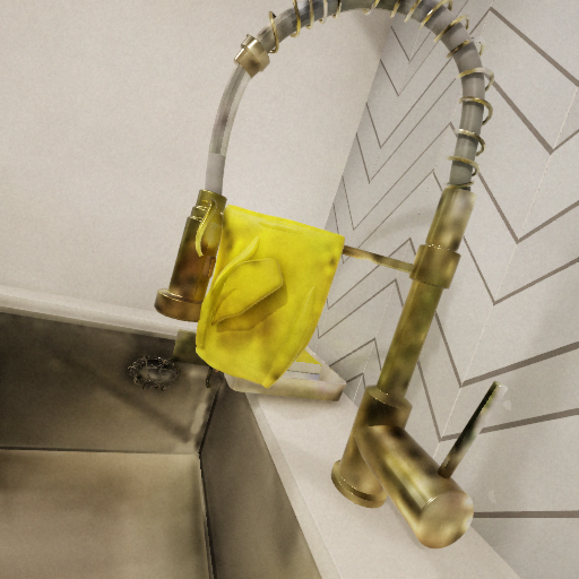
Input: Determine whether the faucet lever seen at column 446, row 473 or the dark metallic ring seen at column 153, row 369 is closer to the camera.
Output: faucet lever
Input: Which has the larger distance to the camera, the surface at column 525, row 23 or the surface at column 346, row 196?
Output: surface at column 346, row 196
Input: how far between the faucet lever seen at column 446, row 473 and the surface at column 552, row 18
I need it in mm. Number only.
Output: 445
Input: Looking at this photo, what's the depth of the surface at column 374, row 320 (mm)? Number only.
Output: 465
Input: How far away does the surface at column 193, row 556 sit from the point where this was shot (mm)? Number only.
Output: 415
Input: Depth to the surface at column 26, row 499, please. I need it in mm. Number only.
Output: 422
